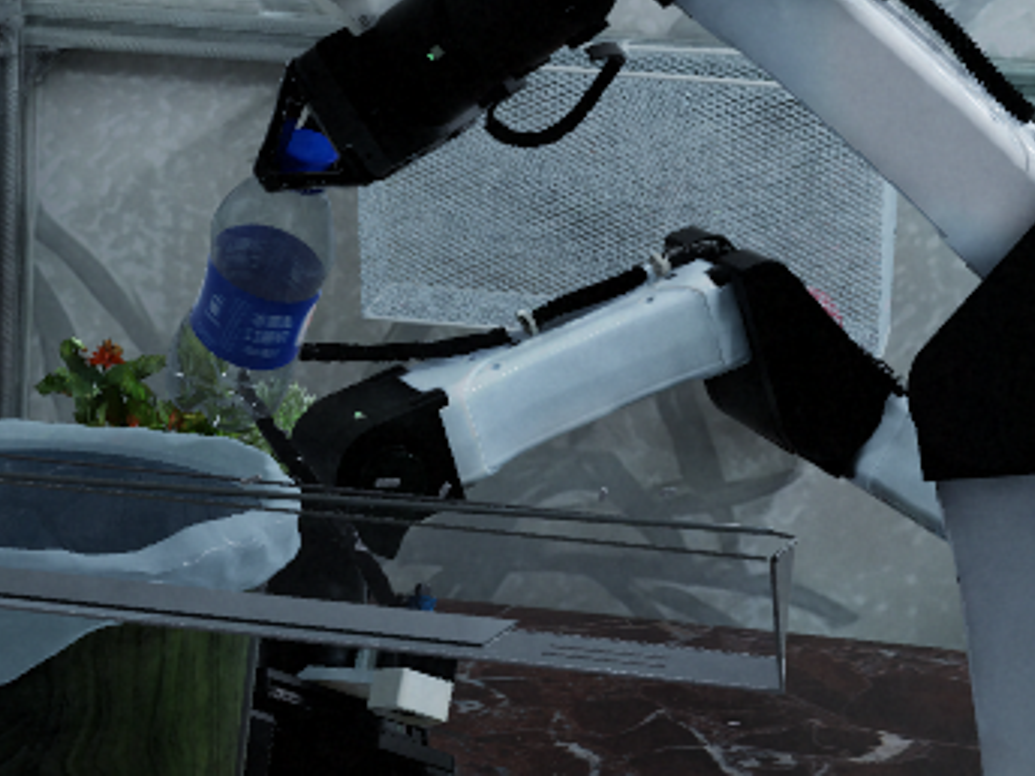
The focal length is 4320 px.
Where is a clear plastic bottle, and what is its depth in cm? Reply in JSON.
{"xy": [215, 374], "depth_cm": 203.7}
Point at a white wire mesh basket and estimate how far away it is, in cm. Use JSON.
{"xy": [440, 296], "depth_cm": 278.9}
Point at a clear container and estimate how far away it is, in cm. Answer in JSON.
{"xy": [145, 536], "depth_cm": 157.8}
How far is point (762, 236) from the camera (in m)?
2.755
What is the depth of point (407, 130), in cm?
192.0
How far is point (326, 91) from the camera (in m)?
1.911
